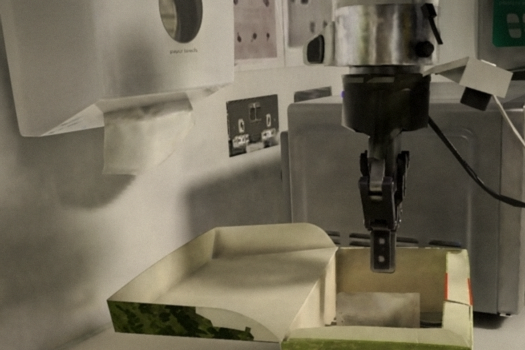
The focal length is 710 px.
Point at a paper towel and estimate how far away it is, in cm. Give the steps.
Location: (125, 138)
Edges: (143, 106), (152, 171)
Apparent size = √((152 - 143)² + (171 - 106)²) = 66 px
Real size ≈ 7.6 cm
Depth = focal length · real size / apparent size = 710 · 7.6 / 66 = 81.8 cm
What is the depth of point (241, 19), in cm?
107.2
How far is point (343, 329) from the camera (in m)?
0.512
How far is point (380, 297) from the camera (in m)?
0.647
